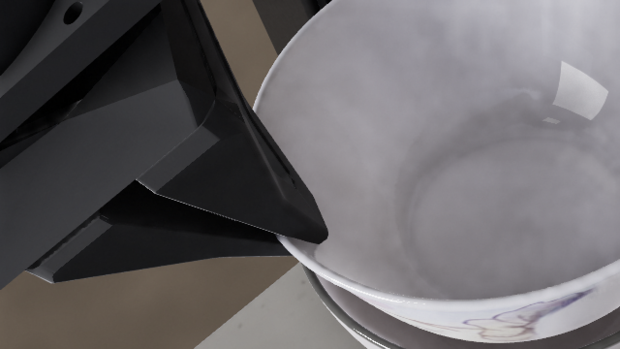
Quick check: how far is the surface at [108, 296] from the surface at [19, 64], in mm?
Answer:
1317
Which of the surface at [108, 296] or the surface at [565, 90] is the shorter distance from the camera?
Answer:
surface at [565, 90]
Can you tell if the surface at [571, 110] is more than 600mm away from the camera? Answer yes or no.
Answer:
No.
